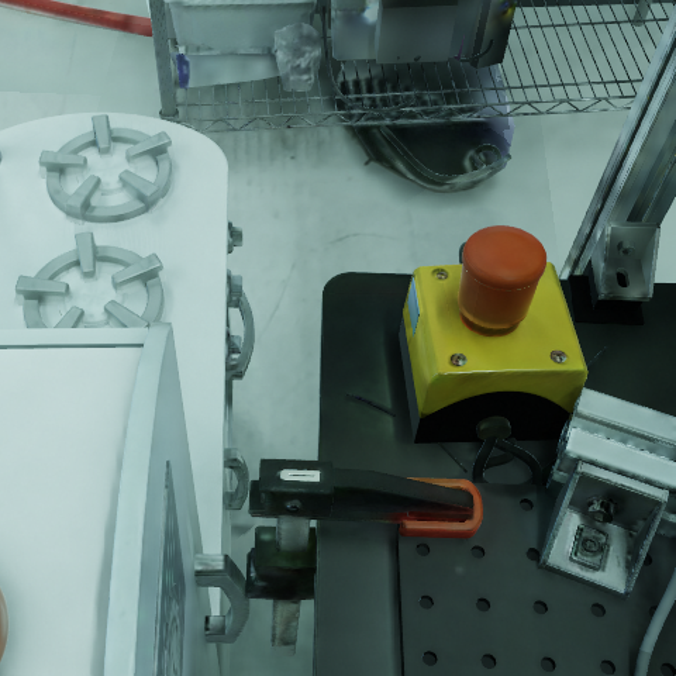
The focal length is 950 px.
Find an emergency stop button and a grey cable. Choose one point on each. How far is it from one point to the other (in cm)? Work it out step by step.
Emergency stop button: pixel (517, 331), depth ≈ 45.9 cm
Grey cable: pixel (645, 655), depth ≈ 40.1 cm
Gap across the image ≈ 14.2 cm
Depth gap = 45.9 - 40.1 = 5.8 cm
Total distance = sqrt(gap across the image^2 + depth gap^2) = sqrt(14.2^2 + 5.8^2) = 15.3 cm
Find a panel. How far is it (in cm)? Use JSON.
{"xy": [138, 638], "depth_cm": 28.1}
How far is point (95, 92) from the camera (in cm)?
176.1
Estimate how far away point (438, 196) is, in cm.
157.0
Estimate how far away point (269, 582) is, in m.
0.51
